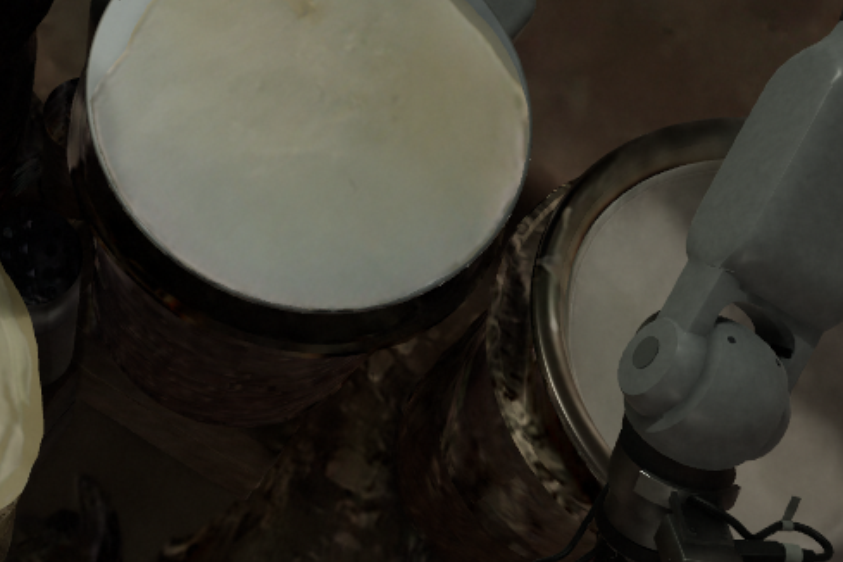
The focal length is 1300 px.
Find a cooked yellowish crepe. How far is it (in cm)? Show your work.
Location: (283, 133)
Edges: (146, 7), (490, 236)
Apparent size = √((490 − 146)² + (236 − 7)²) = 413 px
Physical size ≈ 36.3 cm
Distance from the camera = focal length × physical size / apparent size = 1300 × 36.3 / 413 = 114.3 cm
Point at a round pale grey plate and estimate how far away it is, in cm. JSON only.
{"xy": [104, 47], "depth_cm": 113.3}
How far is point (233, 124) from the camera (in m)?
1.12
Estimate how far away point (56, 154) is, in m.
1.46
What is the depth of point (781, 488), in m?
1.25
